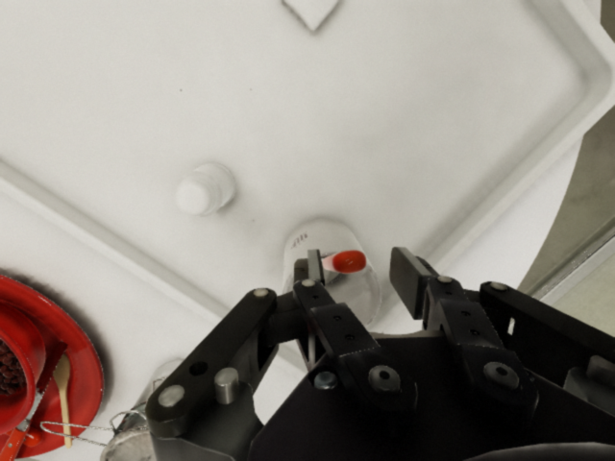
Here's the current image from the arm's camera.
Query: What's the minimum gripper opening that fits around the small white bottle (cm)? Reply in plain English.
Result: The real width of the small white bottle is roughly 3.8 cm.
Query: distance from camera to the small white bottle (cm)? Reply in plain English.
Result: The small white bottle appears at a camera distance of 25.3 cm.
